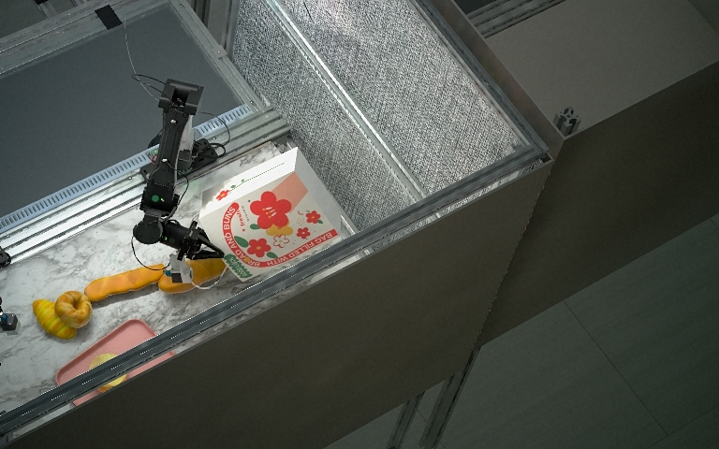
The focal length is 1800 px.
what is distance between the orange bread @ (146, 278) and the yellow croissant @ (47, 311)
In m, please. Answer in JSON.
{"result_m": 0.26}
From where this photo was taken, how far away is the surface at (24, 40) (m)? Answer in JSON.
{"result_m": 4.77}
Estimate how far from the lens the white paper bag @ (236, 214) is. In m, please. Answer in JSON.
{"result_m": 4.25}
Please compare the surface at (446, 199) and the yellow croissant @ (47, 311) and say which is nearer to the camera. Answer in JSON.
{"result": "surface at (446, 199)"}
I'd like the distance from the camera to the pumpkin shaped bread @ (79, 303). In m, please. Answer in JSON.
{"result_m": 4.35}
